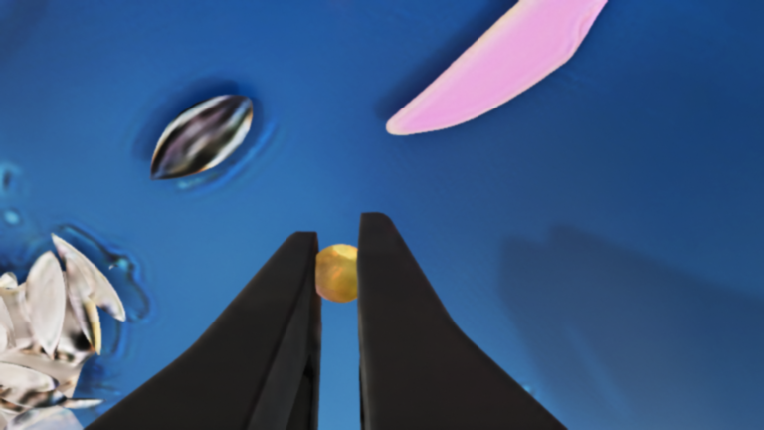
[INFO] the pink plastic knife left/right of gripper: right
[INFO] the loose sunflower seed at 209,117 lateral offset from the gripper axis: left by 2.3 cm
[INFO] the loose sunflower seed at 209,117 distance along gripper axis: 4.1 cm
[INFO] the pink plastic knife approach depth from the gripper tips: 4.3 cm
